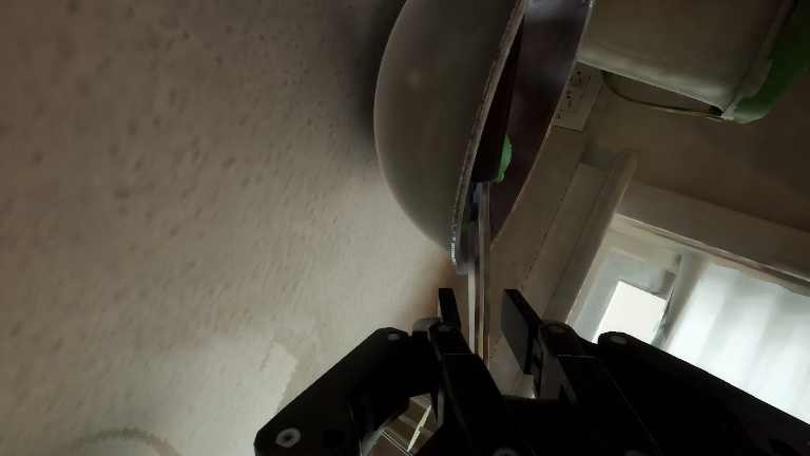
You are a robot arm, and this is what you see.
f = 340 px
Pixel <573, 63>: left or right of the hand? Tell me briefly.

Easy: right.

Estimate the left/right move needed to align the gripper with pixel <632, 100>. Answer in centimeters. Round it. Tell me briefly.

Estimate: 21 cm right.

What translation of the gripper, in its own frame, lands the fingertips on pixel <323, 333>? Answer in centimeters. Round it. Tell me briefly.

Travel 10 cm left, 5 cm down and 6 cm forward.

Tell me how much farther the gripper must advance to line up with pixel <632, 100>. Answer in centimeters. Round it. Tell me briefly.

Close to 25 cm.

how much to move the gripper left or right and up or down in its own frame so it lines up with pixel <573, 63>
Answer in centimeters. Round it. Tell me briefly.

Shift 9 cm right and 14 cm up.

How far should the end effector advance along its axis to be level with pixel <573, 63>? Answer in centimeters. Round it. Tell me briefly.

Roughly 11 cm ahead of the tips.

